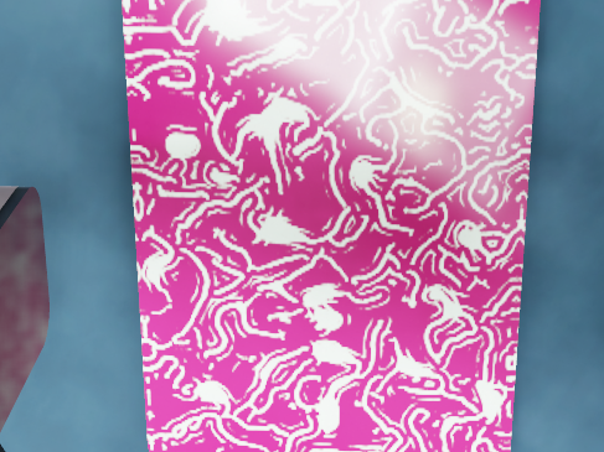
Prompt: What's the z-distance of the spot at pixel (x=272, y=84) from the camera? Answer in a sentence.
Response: As far as I can tell, the spot at pixel (x=272, y=84) is 6.4 inches from the camera.

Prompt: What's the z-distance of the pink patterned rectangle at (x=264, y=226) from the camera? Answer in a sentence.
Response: As far as I can tell, the pink patterned rectangle at (x=264, y=226) is 6.7 inches from the camera.

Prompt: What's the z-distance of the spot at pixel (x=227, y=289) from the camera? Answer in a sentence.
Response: As far as I can tell, the spot at pixel (x=227, y=289) is 6.9 inches from the camera.

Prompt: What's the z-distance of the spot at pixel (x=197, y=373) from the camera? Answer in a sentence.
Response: As far as I can tell, the spot at pixel (x=197, y=373) is 7.1 inches from the camera.

